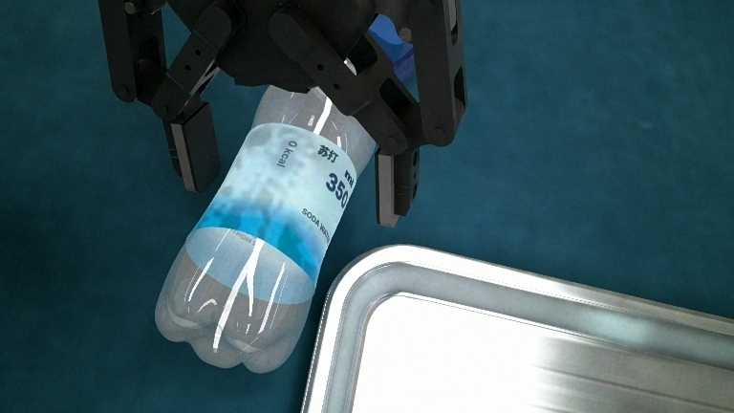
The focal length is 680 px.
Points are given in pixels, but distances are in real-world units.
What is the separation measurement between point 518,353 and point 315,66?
17.0 centimetres

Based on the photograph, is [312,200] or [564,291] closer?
[312,200]

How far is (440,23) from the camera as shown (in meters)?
0.23

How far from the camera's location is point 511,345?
0.33 metres

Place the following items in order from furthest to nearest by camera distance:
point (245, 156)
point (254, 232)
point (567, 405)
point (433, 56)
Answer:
point (567, 405), point (245, 156), point (254, 232), point (433, 56)

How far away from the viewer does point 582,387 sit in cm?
32.1

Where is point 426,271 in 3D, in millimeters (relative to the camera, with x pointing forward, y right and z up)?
(320, 28, -30)

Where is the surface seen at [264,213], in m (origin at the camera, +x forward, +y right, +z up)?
(0.272, -0.041, -0.003)

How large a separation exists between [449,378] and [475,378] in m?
0.01

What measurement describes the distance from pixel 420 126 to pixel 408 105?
0.051 ft

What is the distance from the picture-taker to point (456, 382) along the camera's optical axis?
0.31m

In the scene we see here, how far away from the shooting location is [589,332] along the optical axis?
33.2cm

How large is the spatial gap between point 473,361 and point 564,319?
5.1 cm

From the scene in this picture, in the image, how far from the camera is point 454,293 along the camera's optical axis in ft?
1.07

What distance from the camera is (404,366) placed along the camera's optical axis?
311mm

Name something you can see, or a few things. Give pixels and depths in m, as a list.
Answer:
- clear water bottle (257, 283): 0.257 m

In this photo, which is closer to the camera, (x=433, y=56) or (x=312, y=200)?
(x=433, y=56)

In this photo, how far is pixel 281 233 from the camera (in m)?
0.27
